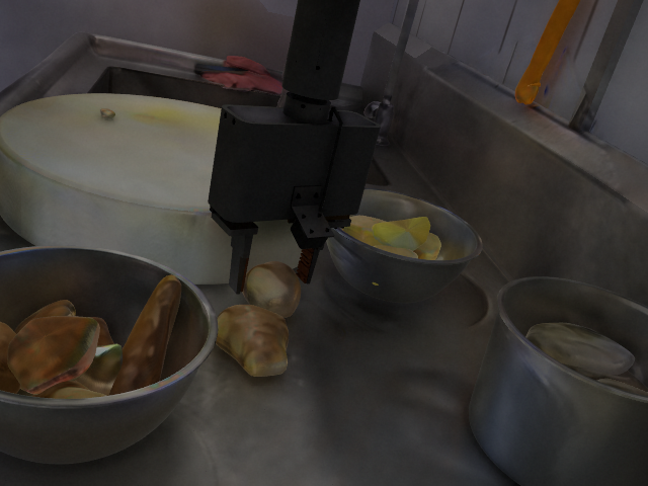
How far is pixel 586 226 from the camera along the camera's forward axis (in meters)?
0.63

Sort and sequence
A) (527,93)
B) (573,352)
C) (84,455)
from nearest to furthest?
(84,455) → (573,352) → (527,93)

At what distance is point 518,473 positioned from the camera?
0.44 meters

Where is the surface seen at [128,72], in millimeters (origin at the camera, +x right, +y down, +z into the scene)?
(-419, -365, 1307)

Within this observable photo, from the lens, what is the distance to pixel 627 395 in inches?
14.91

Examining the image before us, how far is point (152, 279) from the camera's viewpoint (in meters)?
0.46

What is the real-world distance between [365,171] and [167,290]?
0.21 metres

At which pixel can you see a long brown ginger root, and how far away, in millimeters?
(137,352), 404 millimeters

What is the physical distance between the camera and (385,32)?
1.43 meters

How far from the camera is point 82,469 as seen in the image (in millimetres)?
371

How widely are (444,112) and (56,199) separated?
657 mm

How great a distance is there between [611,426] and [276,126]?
1.011 feet

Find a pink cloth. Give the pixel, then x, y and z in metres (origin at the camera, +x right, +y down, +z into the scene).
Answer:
[242, 79], at (-0.183, -0.367, 1.377)

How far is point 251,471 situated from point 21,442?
142 mm

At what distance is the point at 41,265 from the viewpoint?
439mm

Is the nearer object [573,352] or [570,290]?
[573,352]

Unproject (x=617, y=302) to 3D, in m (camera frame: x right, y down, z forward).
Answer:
(0.241, 0.049, 0.511)

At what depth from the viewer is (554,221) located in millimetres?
684
